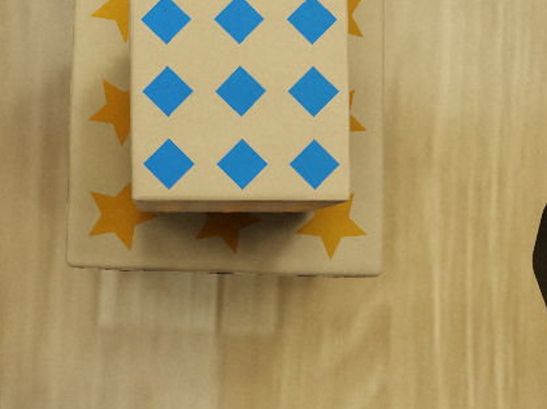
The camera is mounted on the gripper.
- Give me the fingertip distance to the small patterned cube located at <196, 70>.
(a) 22 mm (b) 12 mm (c) 7 mm (d) 4 mm
- (a) 22 mm
- Would the gripper have to move left or right to meet point <55, 72>?
(a) left (b) right
- (a) left
- Along the approach direction, how far must the gripper still advance to reach point <55, 72>?
(a) 60 mm (b) 39 mm (c) 138 mm (d) 91 mm
- (d) 91 mm
